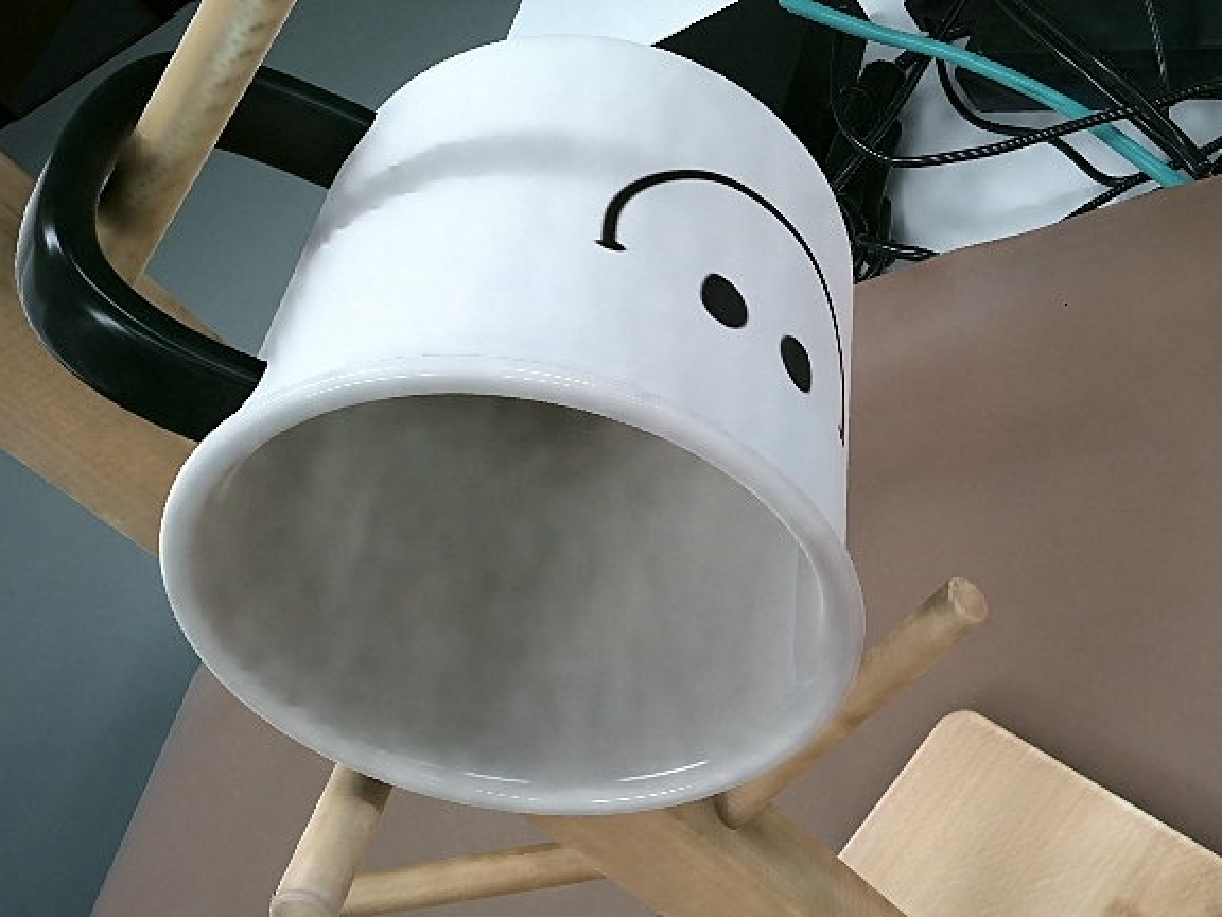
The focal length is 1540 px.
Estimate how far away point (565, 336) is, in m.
0.188
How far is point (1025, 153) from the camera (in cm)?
68.5
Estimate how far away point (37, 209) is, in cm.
19.8
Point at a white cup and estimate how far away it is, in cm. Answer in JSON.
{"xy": [646, 425], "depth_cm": 18.2}
